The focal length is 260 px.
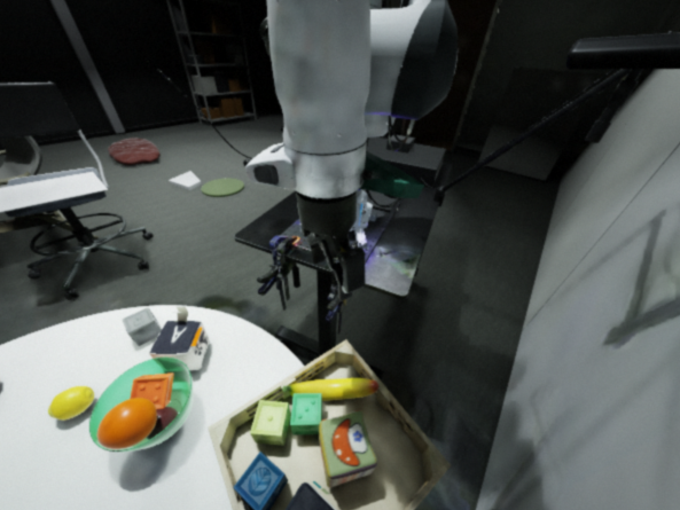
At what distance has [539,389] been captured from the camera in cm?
94.9

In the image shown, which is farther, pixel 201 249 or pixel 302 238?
pixel 201 249

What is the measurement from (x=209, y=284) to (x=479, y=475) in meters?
1.785

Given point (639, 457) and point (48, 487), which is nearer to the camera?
point (48, 487)

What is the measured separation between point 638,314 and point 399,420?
2.193ft

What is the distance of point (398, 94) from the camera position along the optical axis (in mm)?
275

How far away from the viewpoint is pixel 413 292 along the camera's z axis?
5.929 feet

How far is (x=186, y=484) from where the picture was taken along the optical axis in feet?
1.389

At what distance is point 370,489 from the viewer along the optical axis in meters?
0.422

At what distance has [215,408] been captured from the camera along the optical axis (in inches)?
20.19

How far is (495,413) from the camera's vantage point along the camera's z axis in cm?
121.4

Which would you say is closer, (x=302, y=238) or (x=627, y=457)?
(x=627, y=457)

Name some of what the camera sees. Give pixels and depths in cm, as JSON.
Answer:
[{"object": "yellow banana", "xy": [340, 387], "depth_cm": 51.3}, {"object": "green cube", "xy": [302, 414], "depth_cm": 46.1}, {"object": "black white cube", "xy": [187, 336], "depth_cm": 54.5}, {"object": "grey cube", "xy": [143, 323], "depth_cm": 60.0}, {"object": "toy orange", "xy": [129, 416], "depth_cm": 39.2}]

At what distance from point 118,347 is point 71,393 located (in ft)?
0.448

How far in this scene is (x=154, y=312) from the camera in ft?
2.254

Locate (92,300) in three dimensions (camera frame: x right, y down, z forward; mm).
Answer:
(-1564, 291, 1628)

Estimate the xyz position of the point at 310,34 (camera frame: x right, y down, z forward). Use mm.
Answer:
(-22, -158, 189)

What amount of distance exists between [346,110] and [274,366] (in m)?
0.544
